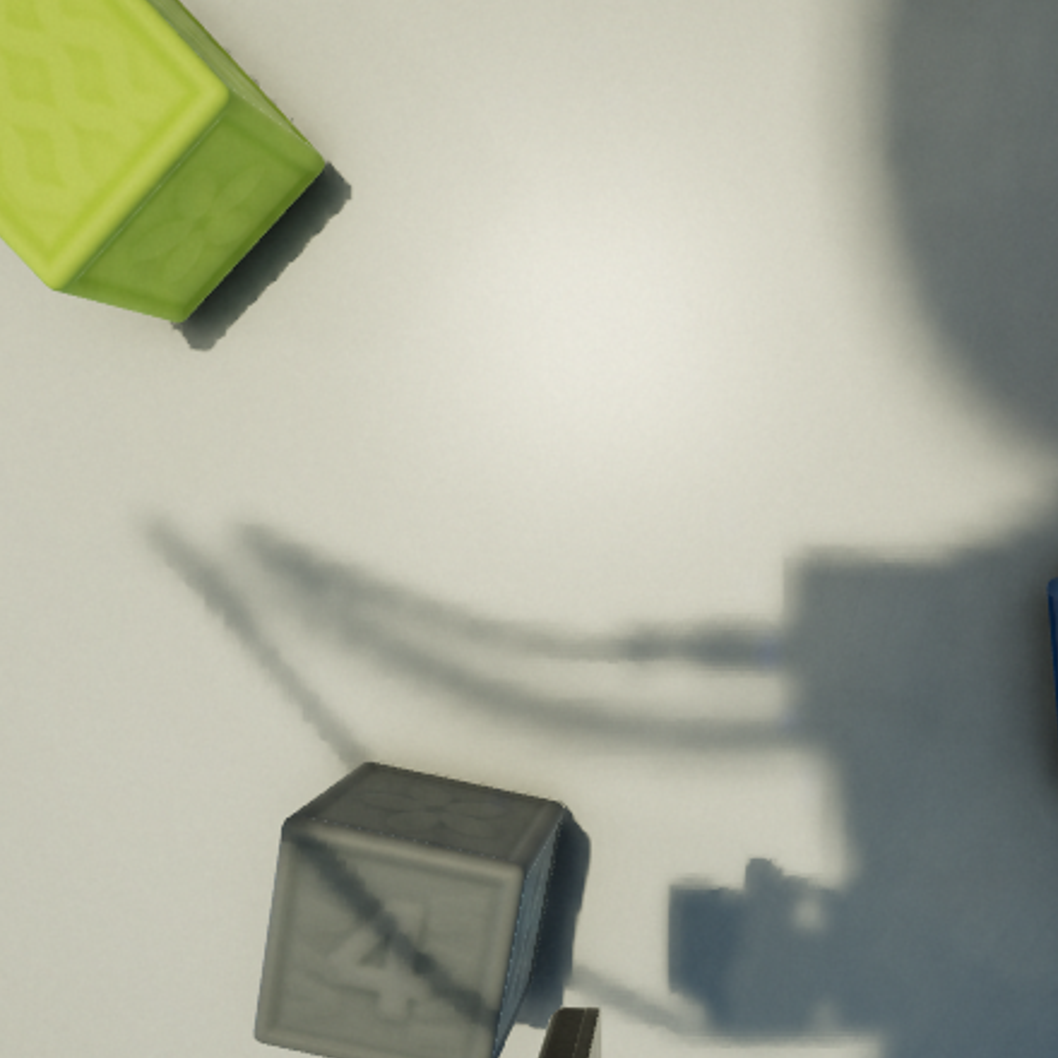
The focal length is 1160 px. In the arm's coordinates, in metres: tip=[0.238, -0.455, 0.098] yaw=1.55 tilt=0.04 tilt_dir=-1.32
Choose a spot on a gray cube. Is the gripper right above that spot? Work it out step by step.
Gray cube: pixel (460, 917)
Where the gripper would land: (844, 787)
Offset right in the picture ≈ -0.086 m
Offset up in the picture ≈ -0.018 m
Picture right, in the arm's axes = (cos(yaw), sin(yaw)) = (cos(1.55), sin(1.55)) = (0.021, 1.000)
Picture up, in the arm's axes = (-sin(yaw), cos(yaw)) = (-1.000, 0.021)
Move = offset right × picture right + offset up × picture up = -0.086 × (0.021, 1.000) + (-0.018) × (-1.000, 0.021) = (0.016, -0.086) m
Goal = tip + move = (0.238, -0.455) + (0.016, -0.086) = (0.254, -0.541) m
Distance to move = √(0.016² + (-0.086)²) = 0.087 m
Lined up (within 0.02 m)? 0.087 ≥ 0.02, so no
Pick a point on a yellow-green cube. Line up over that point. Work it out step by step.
Yellow-green cube: pixel (176, 150)
Where the gripper would land: (844, 787)
Offset right in the picture ≈ -0.138 m
Offset up in the picture ≈ 0.137 m
Picture right, in the arm's axes = (cos(yaw), sin(yaw)) = (cos(1.55), sin(1.55)) = (0.021, 1.000)
Picture up, in the arm's axes = (-sin(yaw), cos(yaw)) = (-1.000, 0.021)
Move = offset right × picture right + offset up × picture up = -0.138 × (0.021, 1.000) + 0.137 × (-1.000, 0.021) = (-0.140, -0.135) m
Goal = tip + move = (0.238, -0.455) + (-0.140, -0.135) = (0.098, -0.590) m
Distance to move = √((-0.140)² + (-0.135)²) = 0.194 m
Lined up before moving (within 0.02 m)? 0.194 ≥ 0.02, so no
